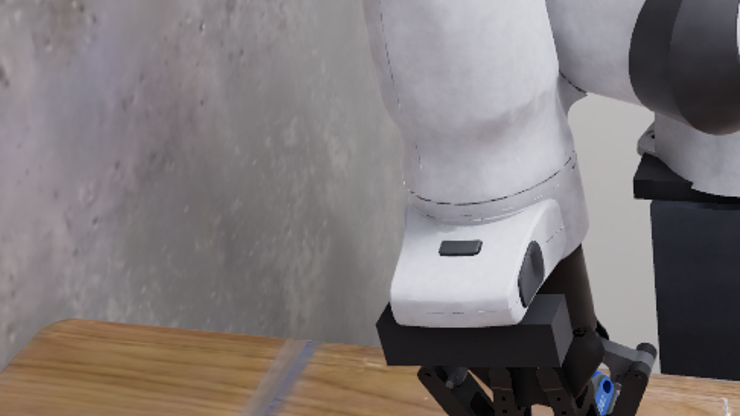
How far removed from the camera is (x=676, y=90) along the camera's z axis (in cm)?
71.2

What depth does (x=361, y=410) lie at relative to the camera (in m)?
1.097

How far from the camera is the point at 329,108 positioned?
1709 millimetres

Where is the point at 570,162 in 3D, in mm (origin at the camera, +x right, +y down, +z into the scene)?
(98, -22, 770)

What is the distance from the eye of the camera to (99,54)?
130.2 cm

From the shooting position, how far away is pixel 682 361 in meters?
1.347

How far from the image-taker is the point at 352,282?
1789 mm

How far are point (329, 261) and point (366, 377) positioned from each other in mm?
604

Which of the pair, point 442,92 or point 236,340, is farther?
point 236,340

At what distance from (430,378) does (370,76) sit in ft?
3.192

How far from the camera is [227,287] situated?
152.1cm

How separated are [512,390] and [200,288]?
0.672m

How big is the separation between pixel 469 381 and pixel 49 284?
48.4 centimetres

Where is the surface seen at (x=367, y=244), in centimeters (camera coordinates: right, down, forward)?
(-0.2, 4.2, 182.2)

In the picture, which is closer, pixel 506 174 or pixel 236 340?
pixel 506 174

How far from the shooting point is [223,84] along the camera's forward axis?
4.893 feet

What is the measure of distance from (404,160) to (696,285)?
23.06 inches

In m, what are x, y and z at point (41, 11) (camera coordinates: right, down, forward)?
(-0.249, -0.150, 1.228)

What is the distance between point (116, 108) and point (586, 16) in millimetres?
662

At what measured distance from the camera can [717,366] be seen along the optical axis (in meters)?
1.337
